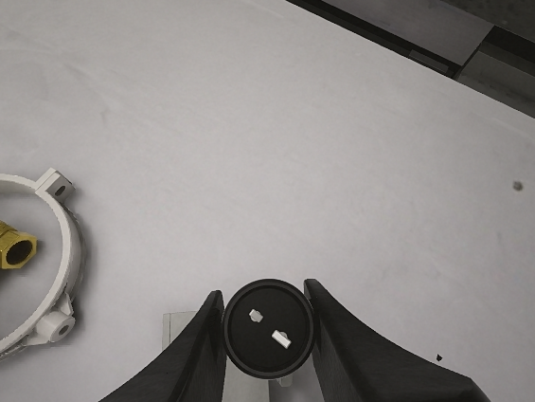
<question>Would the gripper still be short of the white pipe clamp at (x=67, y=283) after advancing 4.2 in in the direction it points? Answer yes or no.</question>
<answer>no</answer>
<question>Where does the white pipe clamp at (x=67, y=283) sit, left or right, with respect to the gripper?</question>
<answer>left</answer>
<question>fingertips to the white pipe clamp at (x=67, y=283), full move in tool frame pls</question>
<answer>4.8 in left, then 1.3 in down, then 2.8 in forward</answer>
